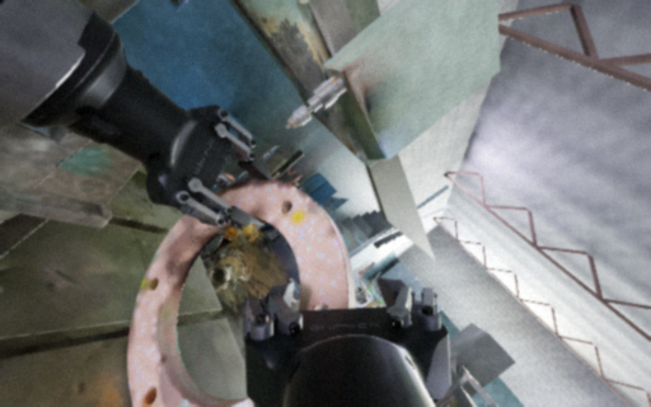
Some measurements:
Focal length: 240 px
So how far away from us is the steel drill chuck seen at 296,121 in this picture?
86.1 cm
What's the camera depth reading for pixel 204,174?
19.4 cm
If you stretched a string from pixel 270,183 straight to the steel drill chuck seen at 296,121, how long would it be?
65.2 cm
